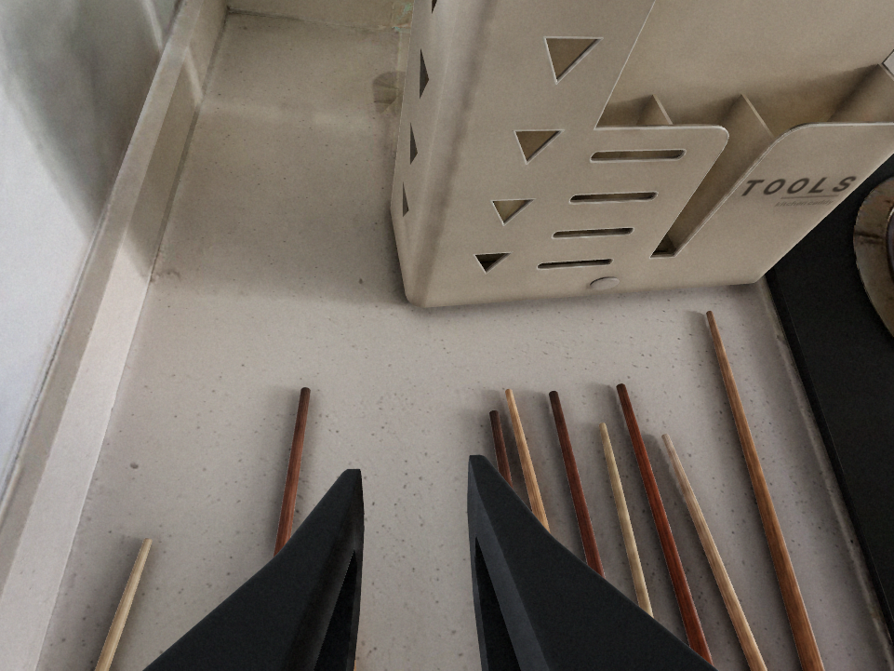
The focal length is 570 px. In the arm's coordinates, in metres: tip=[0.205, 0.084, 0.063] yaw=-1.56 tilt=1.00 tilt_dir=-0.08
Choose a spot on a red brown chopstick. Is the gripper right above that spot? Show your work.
Red brown chopstick: pixel (297, 453)
Spot straight below the gripper: (372, 576)
Offset right in the image ≈ -0.035 m
Offset up in the image ≈ 0.051 m
Image right, in the arm's axes = (cos(yaw), sin(yaw)) = (cos(-1.56), sin(-1.56)) = (0.011, -1.000)
Image up, in the arm's axes = (-sin(yaw), cos(yaw)) = (1.000, 0.011)
Move = offset right × image right + offset up × image up = -0.035 × (0.011, -1.000) + 0.051 × (1.000, 0.011) = (0.051, 0.036) m
Goal = tip + move = (0.205, 0.084) + (0.051, 0.036) = (0.256, 0.120) m
Length of the move = √(0.051² + 0.036²) = 0.062 m
Lined up (within 0.02 m)? 0.062 ≥ 0.02, so no
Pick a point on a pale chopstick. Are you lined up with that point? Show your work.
Pale chopstick: pixel (620, 504)
Spot straight below the gripper: (372, 576)
Offset right in the image ≈ 0.116 m
Offset up in the image ≈ 0.030 m
Image right, in the arm's axes = (cos(yaw), sin(yaw)) = (cos(-1.56), sin(-1.56)) = (0.011, -1.000)
Image up, in the arm's axes = (-sin(yaw), cos(yaw)) = (1.000, 0.011)
Move = offset right × image right + offset up × image up = 0.116 × (0.011, -1.000) + 0.030 × (1.000, 0.011) = (0.031, -0.116) m
Goal = tip + move = (0.205, 0.084) + (0.031, -0.116) = (0.236, -0.032) m
Length of the move = √(0.031² + (-0.116)²) = 0.120 m
Lined up (within 0.02 m)? 0.120 ≥ 0.02, so no
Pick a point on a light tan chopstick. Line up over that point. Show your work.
Light tan chopstick: pixel (527, 467)
Spot straight below the gripper: (372, 576)
Offset right in the image ≈ 0.073 m
Offset up in the image ≈ 0.046 m
Image right, in the arm's axes = (cos(yaw), sin(yaw)) = (cos(-1.56), sin(-1.56)) = (0.011, -1.000)
Image up, in the arm's axes = (-sin(yaw), cos(yaw)) = (1.000, 0.011)
Move = offset right × image right + offset up × image up = 0.073 × (0.011, -1.000) + 0.046 × (1.000, 0.011) = (0.047, -0.072) m
Goal = tip + move = (0.205, 0.084) + (0.047, -0.072) = (0.252, 0.012) m
Length of the move = √(0.047² + (-0.072)²) = 0.086 m
Lined up to begin with (within 0.02 m)? 0.086 ≥ 0.02, so no
